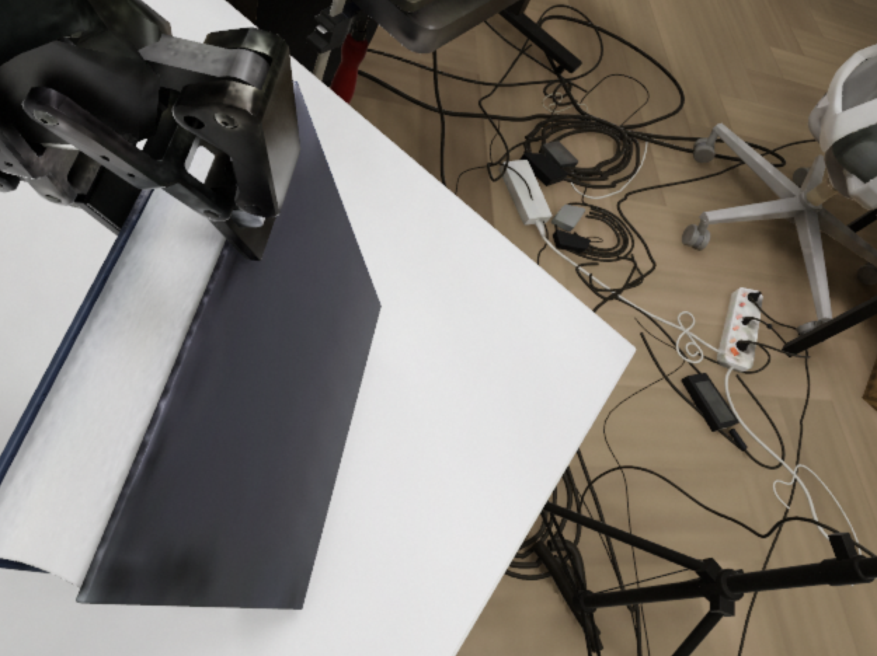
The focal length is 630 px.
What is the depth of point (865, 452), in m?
1.597
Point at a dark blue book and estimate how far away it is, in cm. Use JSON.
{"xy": [136, 401], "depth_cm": 21.3}
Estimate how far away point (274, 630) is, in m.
0.388
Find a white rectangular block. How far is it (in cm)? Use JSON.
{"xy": [521, 195], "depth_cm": 159.8}
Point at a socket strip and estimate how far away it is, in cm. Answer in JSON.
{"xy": [727, 358], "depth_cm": 155.4}
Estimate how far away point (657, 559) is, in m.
1.264
